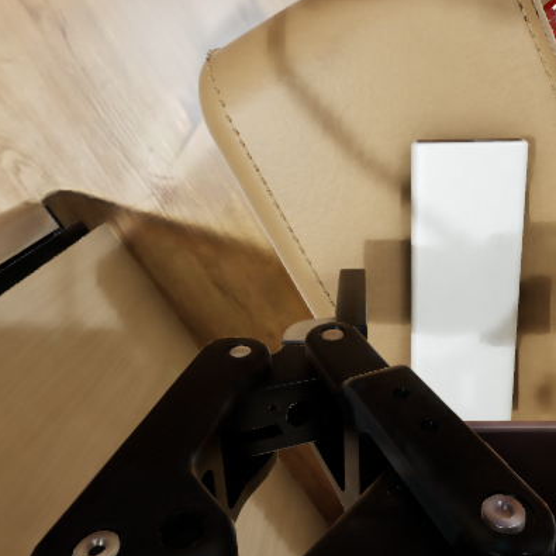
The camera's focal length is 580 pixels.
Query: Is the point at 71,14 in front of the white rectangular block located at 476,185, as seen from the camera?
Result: no
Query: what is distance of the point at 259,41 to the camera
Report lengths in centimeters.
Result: approximately 16.7 cm
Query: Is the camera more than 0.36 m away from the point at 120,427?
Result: yes
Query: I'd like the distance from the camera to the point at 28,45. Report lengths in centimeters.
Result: approximately 85.4 cm
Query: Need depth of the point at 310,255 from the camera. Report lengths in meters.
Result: approximately 0.180 m
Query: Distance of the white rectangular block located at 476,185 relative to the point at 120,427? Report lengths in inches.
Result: approximately 27.1 in
